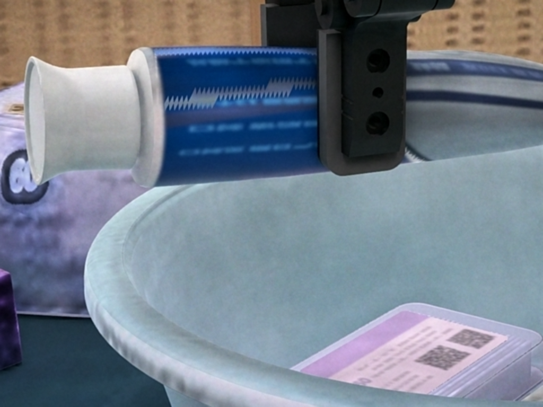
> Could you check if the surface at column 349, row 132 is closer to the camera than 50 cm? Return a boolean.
true
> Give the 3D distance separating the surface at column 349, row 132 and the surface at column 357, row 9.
3.8 cm
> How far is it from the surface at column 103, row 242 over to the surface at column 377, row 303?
14.6 cm
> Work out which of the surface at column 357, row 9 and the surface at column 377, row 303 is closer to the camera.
the surface at column 357, row 9
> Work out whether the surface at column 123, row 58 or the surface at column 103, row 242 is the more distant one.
the surface at column 123, row 58
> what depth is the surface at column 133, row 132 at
32.3 cm
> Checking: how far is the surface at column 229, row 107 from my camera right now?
32.6 cm
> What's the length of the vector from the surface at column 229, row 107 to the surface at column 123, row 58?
94.3 cm
